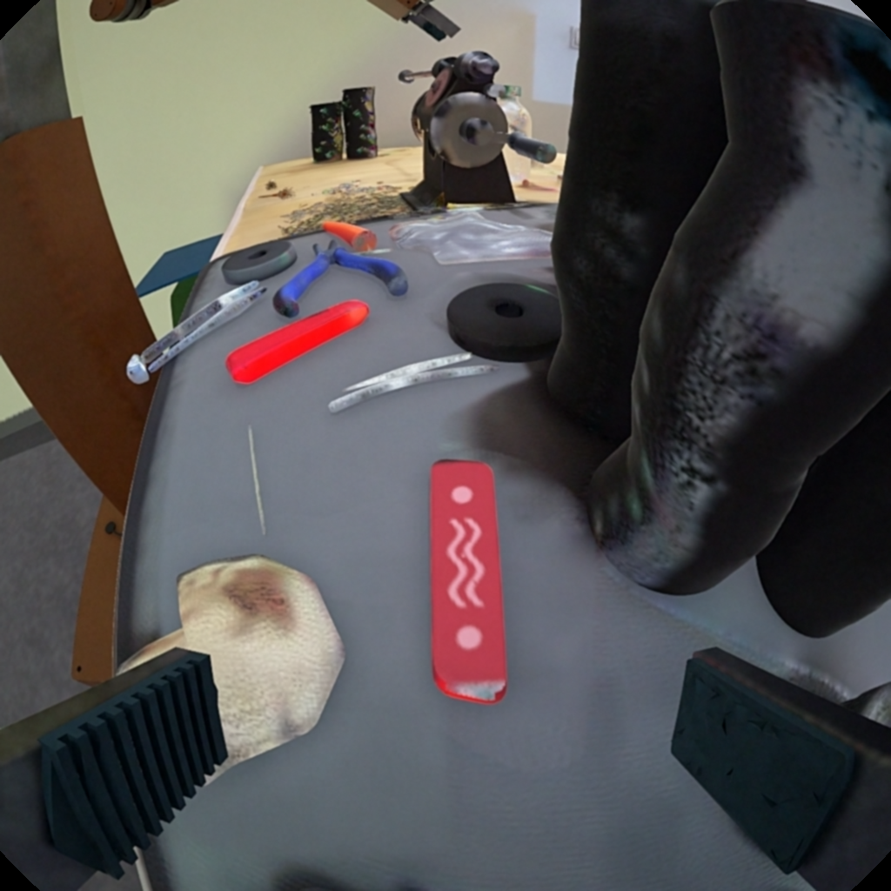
Query: Homework: given the wrist camera view, must the robot's hand move up or down to point directly at the black disc seen at (515, 307)?
Result: Up.
Query: Is the flat red bar seen at (476, 594) on the gripper's line, within 3 cm?
Result: Yes.
Query: Do you know how far the fingertips are from the spot at (260, 822)? Round it.
Result: 8 cm.
Query: I'm trying to aim at the spot at (444, 115) — tell me the sideways and up/down shift. Round it.
Result: Left: 0 cm / up: 37 cm.
Query: Tell me the along-axis distance from the gripper's tips to the black disc seen at (515, 307). Round it.
Result: 14 cm.
Query: What movement along the gripper's own three axes takes its tips to the spot at (539, 525)? Round it.
Result: Right: 3 cm / up: 3 cm / forward: 7 cm.
Query: Could you tell me how far to the left or right the black disc seen at (515, 307) is from the fingers? Round it.
Result: Right: 4 cm.
Query: the depth at the flat red bar seen at (476, 594)? Round it.
Result: 11 cm.
